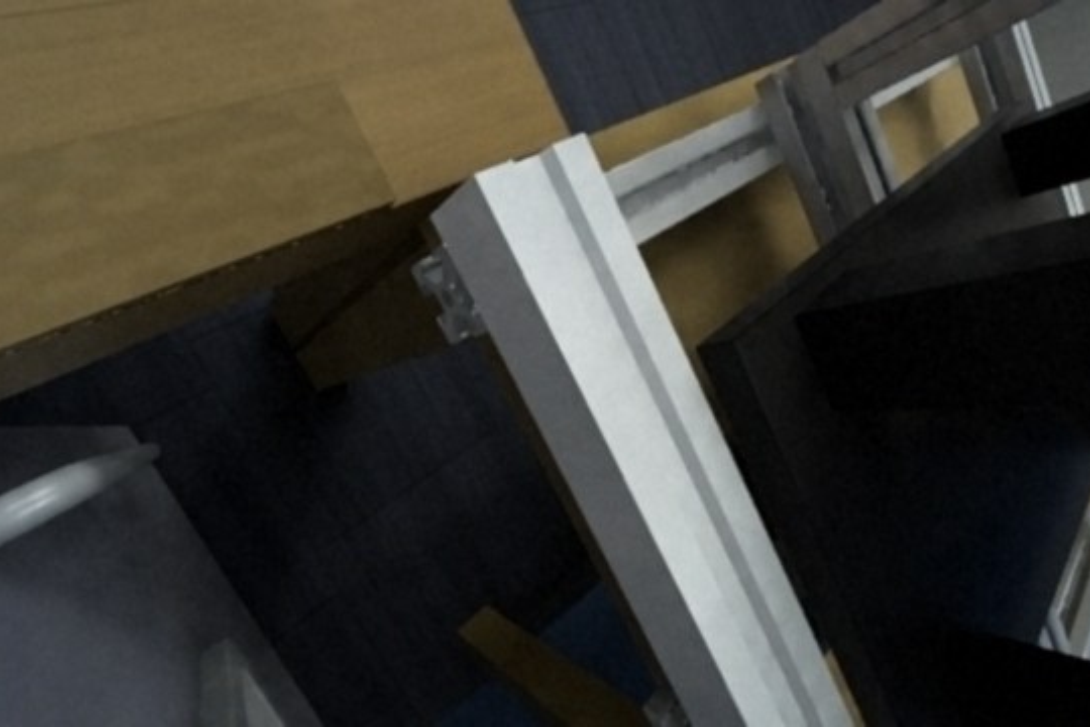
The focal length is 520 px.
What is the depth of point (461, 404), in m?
0.649
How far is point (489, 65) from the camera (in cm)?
18.3
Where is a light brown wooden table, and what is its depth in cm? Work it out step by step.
Location: (65, 215)
Opposite edges: (68, 141), (131, 306)
Size in pixels = sqrt((131 - 68)**2 + (306 - 141)**2) = 177 px
Real size ~ 3.9 cm
Depth = focal length * real size / size in pixels = 520 * 3.9 / 177 = 11.5 cm
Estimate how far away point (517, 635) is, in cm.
55.7
